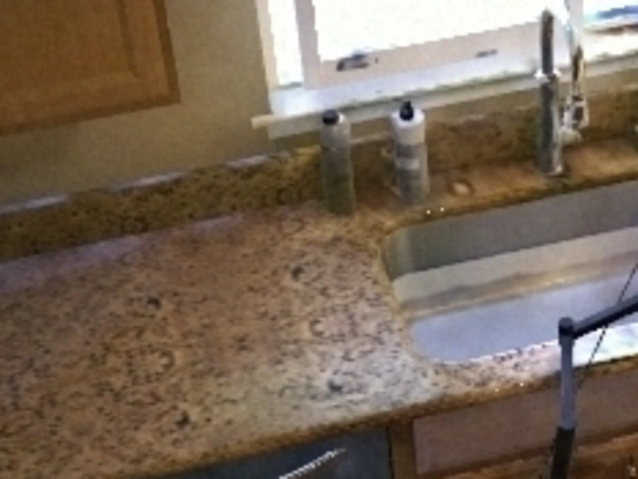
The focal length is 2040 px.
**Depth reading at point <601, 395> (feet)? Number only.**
11.8

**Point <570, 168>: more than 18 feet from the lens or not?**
No

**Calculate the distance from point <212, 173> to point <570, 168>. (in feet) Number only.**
2.3

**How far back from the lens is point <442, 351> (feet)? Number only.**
12.9

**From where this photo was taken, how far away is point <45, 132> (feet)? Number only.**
12.4

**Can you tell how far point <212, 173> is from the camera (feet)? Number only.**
12.7

